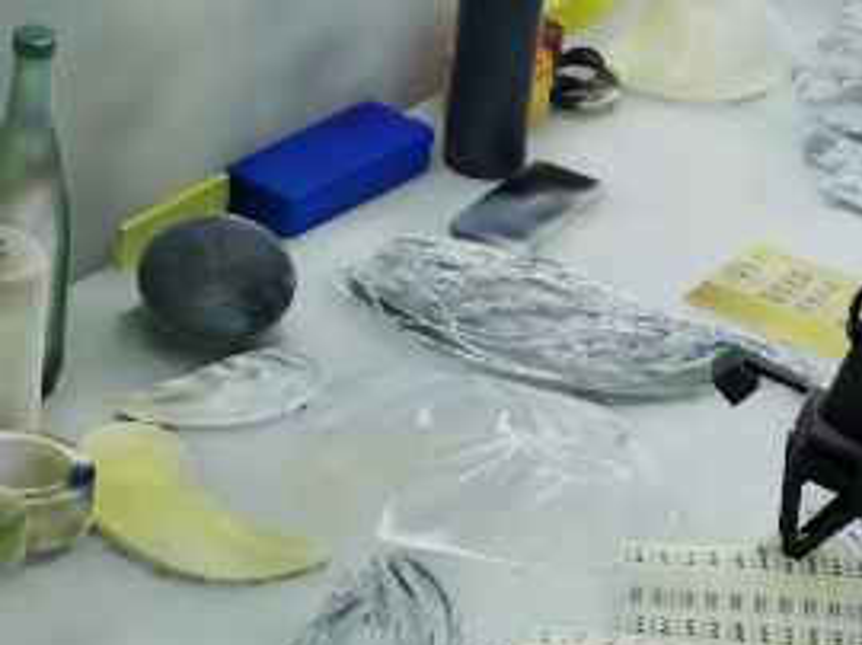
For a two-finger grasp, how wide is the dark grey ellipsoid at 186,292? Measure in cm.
roughly 11 cm
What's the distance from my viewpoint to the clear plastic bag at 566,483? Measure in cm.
roughly 377 cm
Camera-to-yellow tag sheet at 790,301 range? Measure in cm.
roughly 411 cm
